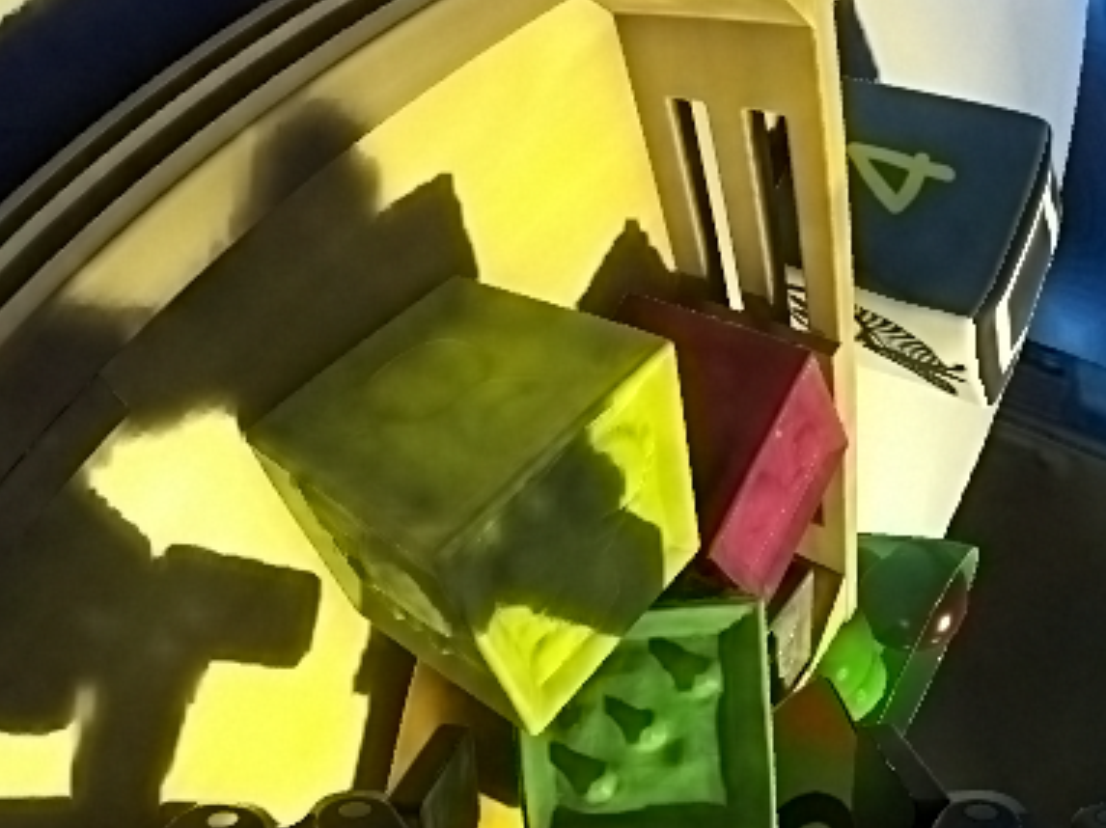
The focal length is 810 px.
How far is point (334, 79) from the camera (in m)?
0.067
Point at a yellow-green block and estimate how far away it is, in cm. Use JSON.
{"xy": [461, 539], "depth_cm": 10.5}
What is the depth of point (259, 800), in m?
0.159
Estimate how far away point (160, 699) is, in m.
0.129
